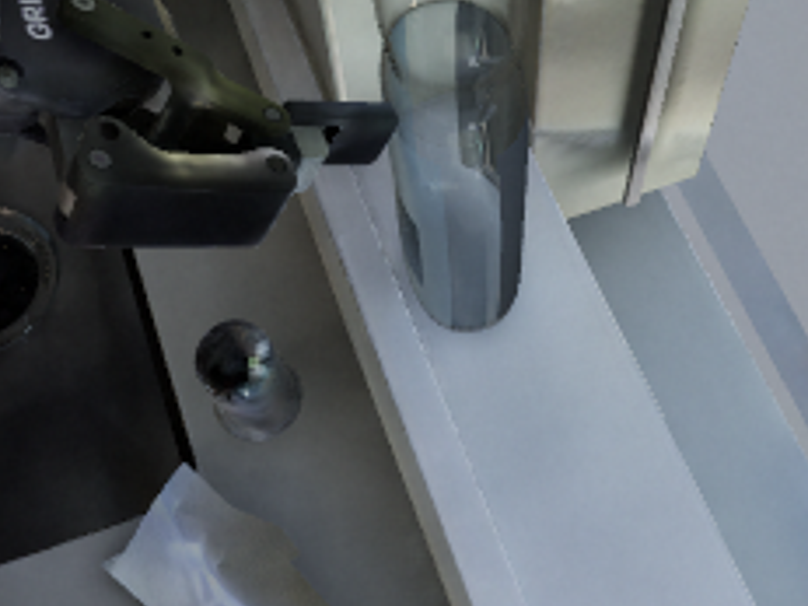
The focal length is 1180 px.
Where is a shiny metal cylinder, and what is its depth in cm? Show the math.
Location: (264, 380)
Edges: (213, 401), (279, 358)
Apparent span = sqrt((279 - 213)^2 + (401 - 358)^2) = 79 px
Real span ≈ 3.7 cm
Depth = focal length * real span / apparent span = 1180 * 3.7 / 79 = 55.3 cm
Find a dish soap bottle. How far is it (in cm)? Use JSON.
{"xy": [466, 138], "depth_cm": 39.3}
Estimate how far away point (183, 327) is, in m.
0.64
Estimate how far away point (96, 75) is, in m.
0.31
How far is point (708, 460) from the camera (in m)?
0.60
